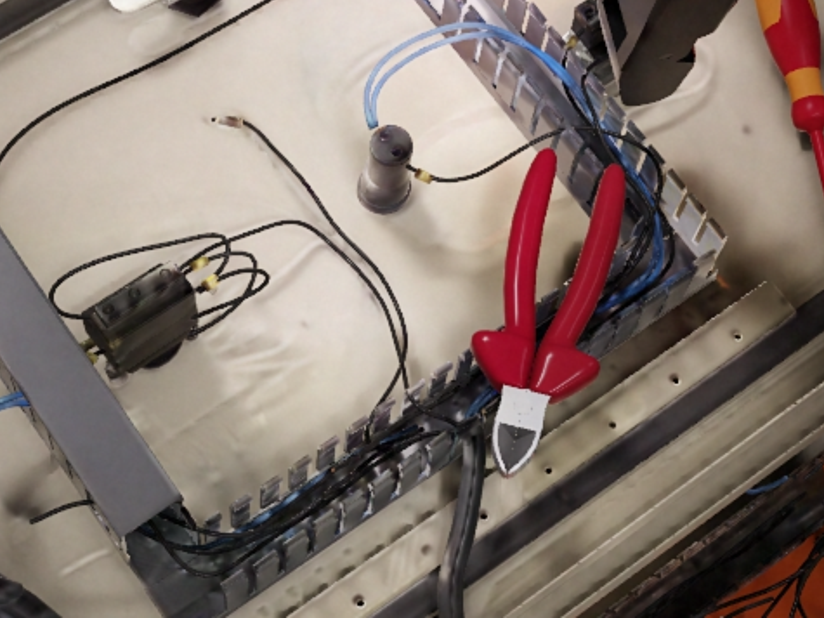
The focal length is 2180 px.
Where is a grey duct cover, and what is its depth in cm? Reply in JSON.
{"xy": [82, 436], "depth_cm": 91.6}
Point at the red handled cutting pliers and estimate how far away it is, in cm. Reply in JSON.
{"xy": [514, 349], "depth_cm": 94.0}
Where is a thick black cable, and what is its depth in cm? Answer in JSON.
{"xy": [450, 563], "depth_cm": 93.8}
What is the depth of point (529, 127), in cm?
104.2
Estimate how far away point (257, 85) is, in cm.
104.7
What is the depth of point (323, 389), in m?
0.992
